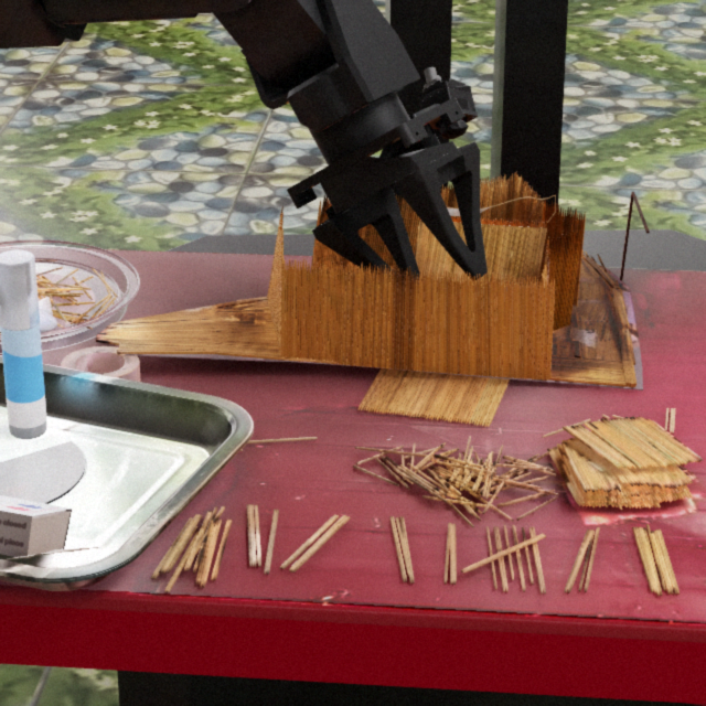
Depth reading at the small box near x=21, y=520? Report lengths in cm. No need to be exact.

The small box near x=21, y=520 lies at roughly 97 centimetres from the camera.

Depth reading at the small wooden sticks near x=181, y=545? Report lengths in cm. No need to be exact.

The small wooden sticks near x=181, y=545 lies at roughly 102 centimetres from the camera.

Depth reading at the glue stick near x=23, y=357? Report lengths in cm. No need to be exact.

The glue stick near x=23, y=357 lies at roughly 110 centimetres from the camera.

Depth reading at pixel x=617, y=478? Report lengths in cm. No need to be exact.

Pixel x=617, y=478 lies at roughly 107 centimetres from the camera.

